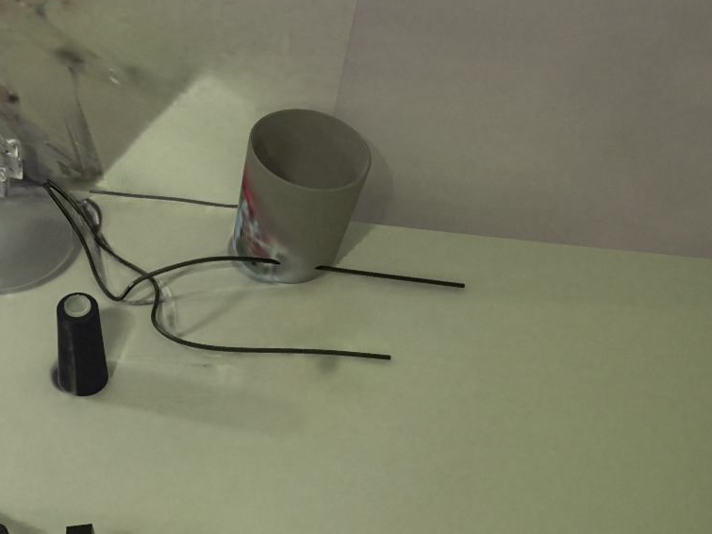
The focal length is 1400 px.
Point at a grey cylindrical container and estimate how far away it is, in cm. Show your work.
Pixel: (306, 166)
Edges: (287, 283), (316, 111)
Apparent size = √((316 - 287)² + (283 - 111)²) = 174 px
Physical size ≈ 21.0 cm
Distance = focal length × physical size / apparent size = 1400 × 21.0 / 174 = 169.0 cm
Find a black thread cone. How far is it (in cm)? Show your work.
Pixel: (77, 331)
Edges: (57, 344), (103, 343)
Apparent size = √((103 - 57)² + (344 - 343)²) = 46 px
Physical size ≈ 4.9 cm
Distance = focal length × physical size / apparent size = 1400 × 4.9 / 46 = 149.1 cm
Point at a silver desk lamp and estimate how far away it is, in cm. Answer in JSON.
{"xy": [2, 209], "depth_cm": 168.6}
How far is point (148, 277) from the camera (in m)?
1.626
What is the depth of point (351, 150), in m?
1.671
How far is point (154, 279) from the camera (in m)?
1.661
